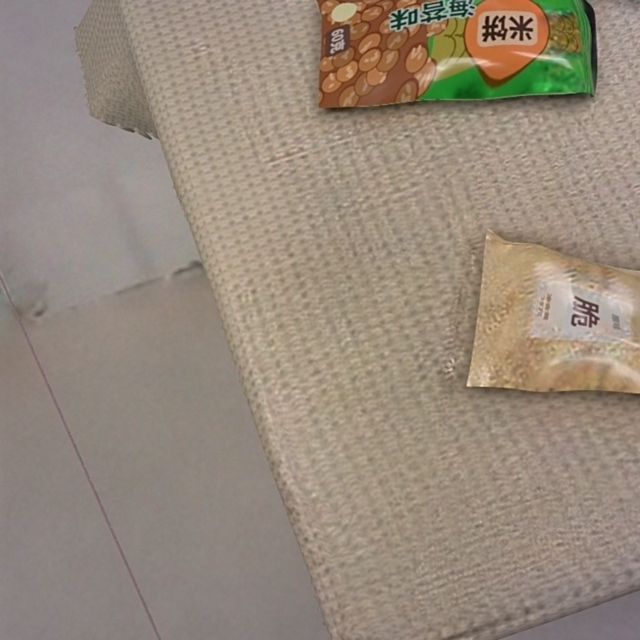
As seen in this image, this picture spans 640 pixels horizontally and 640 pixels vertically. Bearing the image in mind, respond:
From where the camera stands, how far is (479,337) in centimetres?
58.7

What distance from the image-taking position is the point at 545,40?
0.638m

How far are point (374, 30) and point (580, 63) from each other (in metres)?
0.156

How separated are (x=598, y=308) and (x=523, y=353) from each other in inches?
2.39

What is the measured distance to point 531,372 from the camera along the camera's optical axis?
57.5cm

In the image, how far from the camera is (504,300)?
23.06 inches

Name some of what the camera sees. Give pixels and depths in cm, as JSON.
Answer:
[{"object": "beige snack bag", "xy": [584, 321], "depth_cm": 57.6}]

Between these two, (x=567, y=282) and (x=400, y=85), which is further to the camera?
(x=400, y=85)

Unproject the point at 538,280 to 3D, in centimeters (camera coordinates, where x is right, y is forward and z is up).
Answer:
(14.9, 58.5, 2.7)

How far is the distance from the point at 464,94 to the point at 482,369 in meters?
0.215

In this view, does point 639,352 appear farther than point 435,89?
No

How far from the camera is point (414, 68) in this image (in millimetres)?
645

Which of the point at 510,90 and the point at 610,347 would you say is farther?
the point at 510,90

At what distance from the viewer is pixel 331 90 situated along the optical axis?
2.145 ft

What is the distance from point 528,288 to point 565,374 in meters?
0.063

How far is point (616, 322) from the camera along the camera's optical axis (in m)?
0.577

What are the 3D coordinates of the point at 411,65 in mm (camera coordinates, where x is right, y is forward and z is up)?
(69, 645, 191)

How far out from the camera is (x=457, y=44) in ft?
2.100
